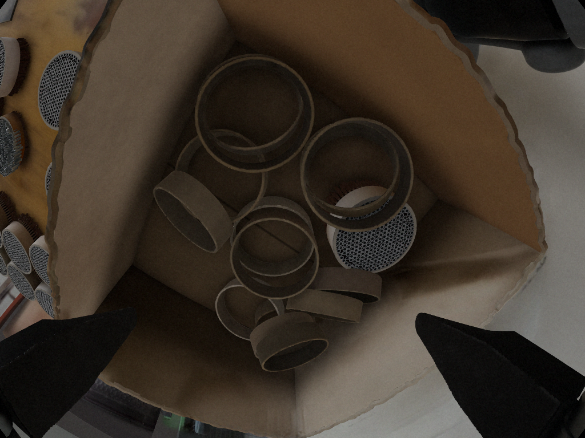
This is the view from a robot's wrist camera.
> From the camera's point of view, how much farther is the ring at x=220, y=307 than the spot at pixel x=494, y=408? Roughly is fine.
11 inches.
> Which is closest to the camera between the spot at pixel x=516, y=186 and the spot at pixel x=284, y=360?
The spot at pixel x=516, y=186.
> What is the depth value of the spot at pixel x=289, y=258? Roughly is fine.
12 inches.
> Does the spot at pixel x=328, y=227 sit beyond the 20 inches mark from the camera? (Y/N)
N.
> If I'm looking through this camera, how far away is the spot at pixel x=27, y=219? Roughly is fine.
10 inches.
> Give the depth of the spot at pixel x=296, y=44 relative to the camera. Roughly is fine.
6 inches.
